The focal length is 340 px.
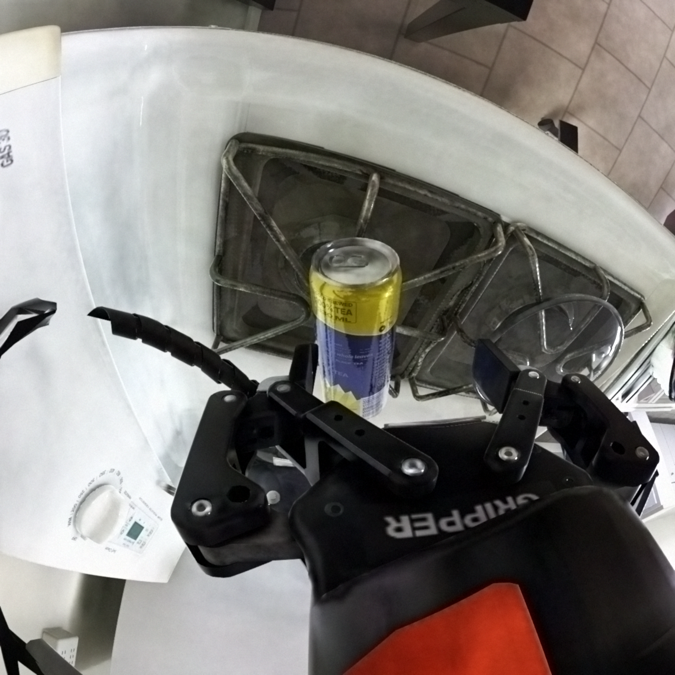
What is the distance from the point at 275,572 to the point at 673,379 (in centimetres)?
92.5

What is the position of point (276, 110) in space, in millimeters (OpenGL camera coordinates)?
(-41, 152, -187)

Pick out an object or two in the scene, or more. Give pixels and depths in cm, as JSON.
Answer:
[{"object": "grate", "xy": [536, 280], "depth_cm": 22.5}, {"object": "oven knob", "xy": [109, 516], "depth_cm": 19.3}]

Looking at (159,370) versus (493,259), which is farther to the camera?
(159,370)

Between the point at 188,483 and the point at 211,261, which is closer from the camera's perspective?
the point at 188,483

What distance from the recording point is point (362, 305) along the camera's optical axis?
0.184m

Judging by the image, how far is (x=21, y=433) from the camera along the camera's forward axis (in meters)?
0.113

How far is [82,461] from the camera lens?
0.172 m

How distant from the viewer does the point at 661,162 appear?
0.775 meters

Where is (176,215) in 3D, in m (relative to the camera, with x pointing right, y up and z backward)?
(-0.132, 0.100, -0.243)

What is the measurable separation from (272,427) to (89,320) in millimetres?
121

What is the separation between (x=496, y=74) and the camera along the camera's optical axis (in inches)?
29.25

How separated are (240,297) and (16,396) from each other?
22.6 centimetres

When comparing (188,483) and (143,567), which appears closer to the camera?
(188,483)

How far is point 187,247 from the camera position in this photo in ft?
0.877

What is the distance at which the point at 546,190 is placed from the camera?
0.667 ft

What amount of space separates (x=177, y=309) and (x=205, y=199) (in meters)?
0.131

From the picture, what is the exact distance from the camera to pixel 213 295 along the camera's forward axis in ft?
1.003
